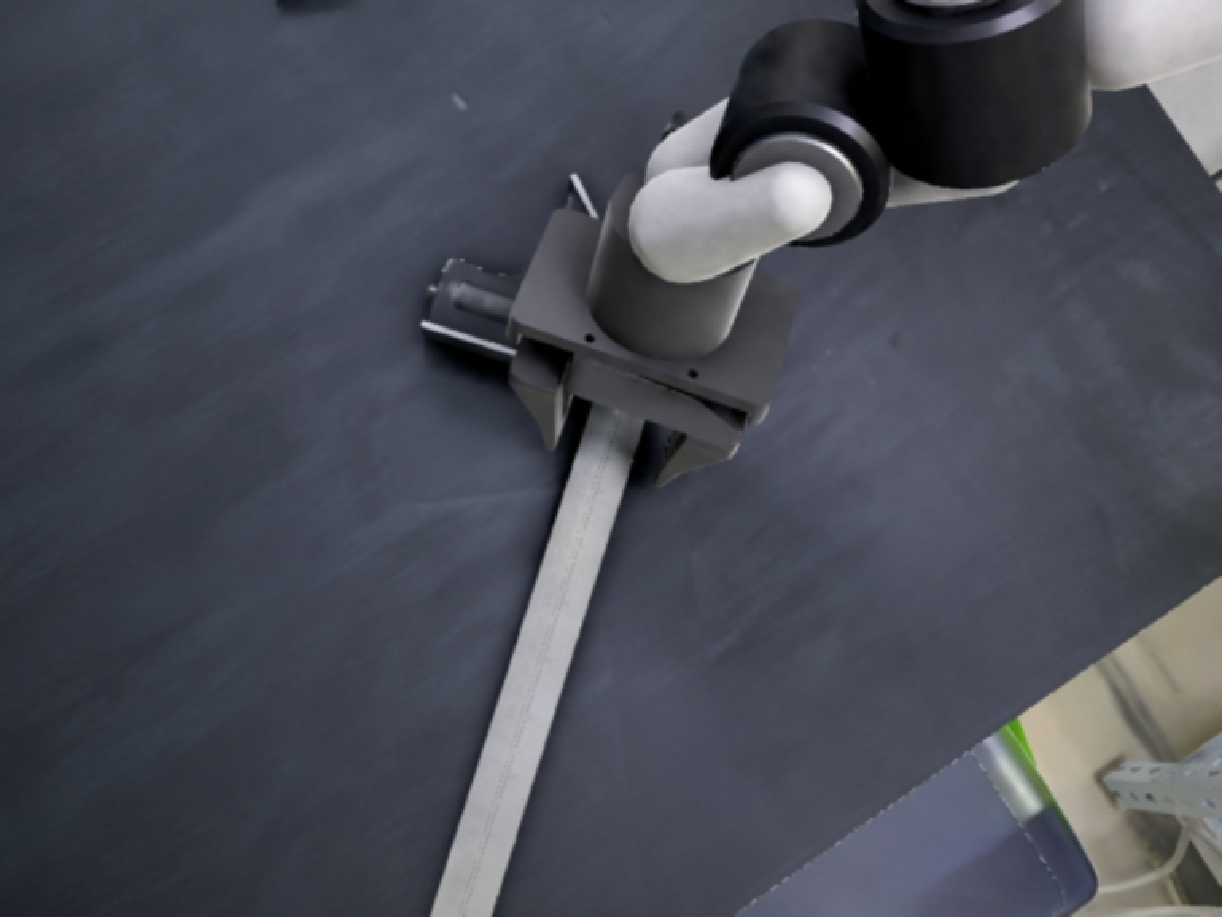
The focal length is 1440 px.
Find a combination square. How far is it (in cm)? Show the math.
Pixel: (556, 599)
Endpoints: (511, 658), (566, 676)
Size in the image = √((566 − 511)² + (676 − 658)²) = 58 px
True size ≈ 2.5 cm
Depth = focal length × true size / size in the image = 1440 × 2.5 / 58 = 62.1 cm
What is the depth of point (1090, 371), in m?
0.666
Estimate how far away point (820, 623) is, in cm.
63.4
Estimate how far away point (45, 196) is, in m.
0.643
